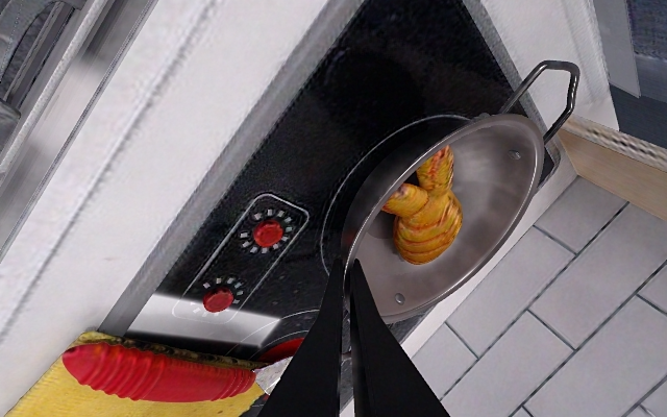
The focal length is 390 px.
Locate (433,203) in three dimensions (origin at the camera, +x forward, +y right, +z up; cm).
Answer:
(14.8, 3.8, 0.2)

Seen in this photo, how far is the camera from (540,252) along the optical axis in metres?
0.274

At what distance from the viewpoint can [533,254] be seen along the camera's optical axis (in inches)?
10.91

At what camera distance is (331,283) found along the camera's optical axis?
0.123 meters

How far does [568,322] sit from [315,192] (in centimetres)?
20.0

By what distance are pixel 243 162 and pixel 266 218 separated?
28 millimetres

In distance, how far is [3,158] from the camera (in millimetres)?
205

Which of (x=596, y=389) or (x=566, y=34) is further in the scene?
(x=596, y=389)

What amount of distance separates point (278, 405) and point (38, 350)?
110 millimetres

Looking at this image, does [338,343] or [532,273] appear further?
[532,273]

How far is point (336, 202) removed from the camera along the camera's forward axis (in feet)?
0.552

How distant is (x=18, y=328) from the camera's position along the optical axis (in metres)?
0.133

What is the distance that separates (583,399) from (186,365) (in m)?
0.228

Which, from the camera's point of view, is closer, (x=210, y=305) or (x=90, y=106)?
(x=90, y=106)

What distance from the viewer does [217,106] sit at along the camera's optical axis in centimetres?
12.5

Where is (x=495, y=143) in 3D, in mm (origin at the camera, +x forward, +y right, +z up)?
(159, 67, 27)

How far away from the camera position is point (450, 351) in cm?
29.1

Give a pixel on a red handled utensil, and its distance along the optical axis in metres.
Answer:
(118,362), 0.139 metres
